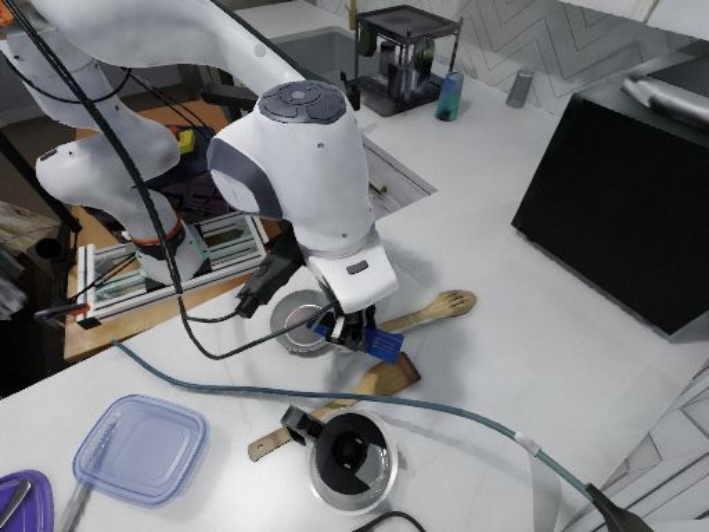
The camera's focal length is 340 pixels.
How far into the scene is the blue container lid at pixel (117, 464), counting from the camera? 44.5 cm
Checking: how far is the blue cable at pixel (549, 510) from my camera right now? 35.6 cm
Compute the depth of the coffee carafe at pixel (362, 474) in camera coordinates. 49.2 cm
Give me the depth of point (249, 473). 49.8 cm
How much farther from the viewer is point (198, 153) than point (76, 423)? 47.8 cm
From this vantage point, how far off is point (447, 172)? 97.9 cm
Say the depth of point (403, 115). 119.8 cm
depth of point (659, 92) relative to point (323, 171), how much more 23.6 cm
